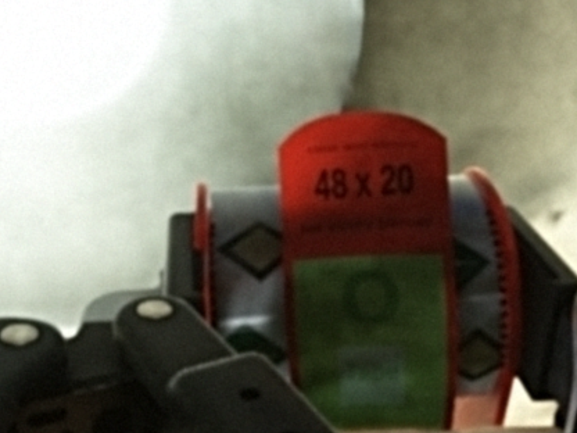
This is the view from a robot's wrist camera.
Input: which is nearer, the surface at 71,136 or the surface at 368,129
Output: the surface at 368,129
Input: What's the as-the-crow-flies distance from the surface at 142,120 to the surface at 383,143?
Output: 4 inches
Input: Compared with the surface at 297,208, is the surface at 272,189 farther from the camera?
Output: yes
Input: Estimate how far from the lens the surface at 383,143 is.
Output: 5 inches
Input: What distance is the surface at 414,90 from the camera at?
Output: 10 inches
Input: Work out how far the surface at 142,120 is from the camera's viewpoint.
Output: 9 inches
